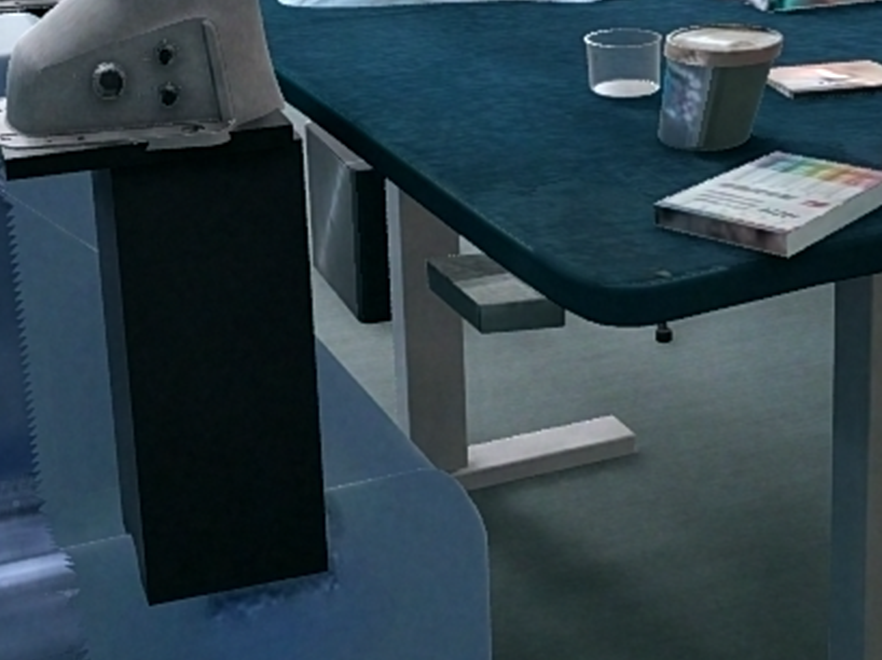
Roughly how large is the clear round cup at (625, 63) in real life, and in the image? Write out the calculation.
Physical size ≈ 5.4 cm
Edges: (588, 63), (659, 63)
Size in pixels = 659 - 588 = 71 px
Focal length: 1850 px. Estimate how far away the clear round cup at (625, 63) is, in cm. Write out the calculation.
Depth = focal length * physical size / size in pixels = 1850 * 5.4 / 71 = 140.7 cm
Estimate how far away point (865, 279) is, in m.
1.339
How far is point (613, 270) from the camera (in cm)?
106.0
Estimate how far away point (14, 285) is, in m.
1.504
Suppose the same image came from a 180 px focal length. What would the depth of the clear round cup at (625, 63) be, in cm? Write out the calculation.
Depth = focal length * physical size / size in pixels = 180 * 5.4 / 71 = 13.7 cm
